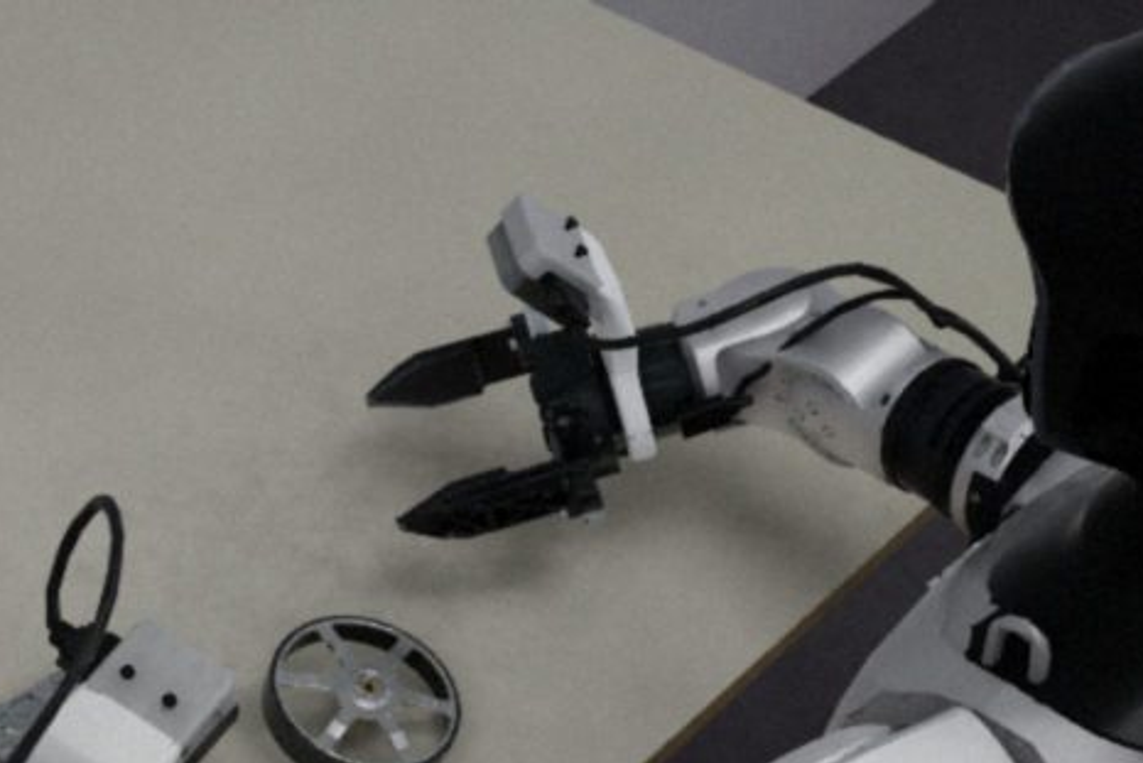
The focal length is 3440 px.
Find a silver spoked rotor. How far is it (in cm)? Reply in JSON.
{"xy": [369, 690], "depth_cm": 147.9}
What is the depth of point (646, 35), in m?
1.892
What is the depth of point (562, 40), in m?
1.887
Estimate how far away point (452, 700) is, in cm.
148.7
